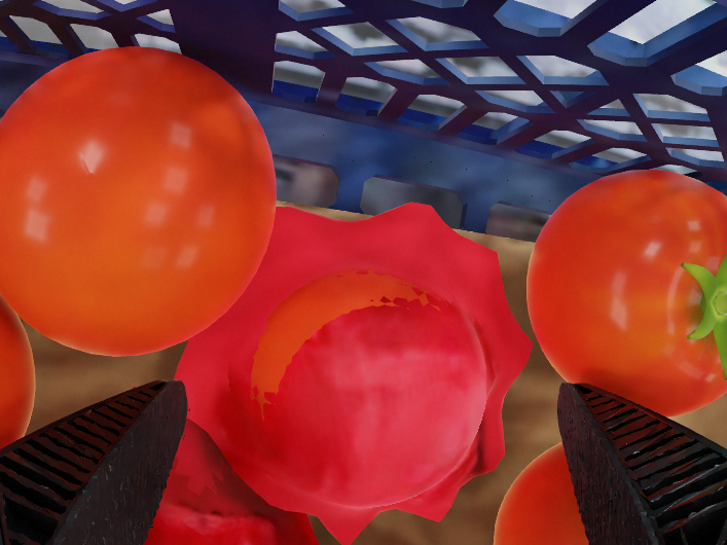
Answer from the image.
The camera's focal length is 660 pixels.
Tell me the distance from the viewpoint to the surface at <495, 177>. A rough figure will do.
Around 0.20 m.
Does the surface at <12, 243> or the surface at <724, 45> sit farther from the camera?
The surface at <12, 243> is further.
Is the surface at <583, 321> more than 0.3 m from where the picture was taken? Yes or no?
no
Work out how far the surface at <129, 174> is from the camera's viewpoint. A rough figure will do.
That's 0.12 m.
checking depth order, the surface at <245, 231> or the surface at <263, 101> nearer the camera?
Pretty sure it's the surface at <245, 231>.
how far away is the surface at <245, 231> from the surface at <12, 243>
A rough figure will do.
roughly 0.05 m
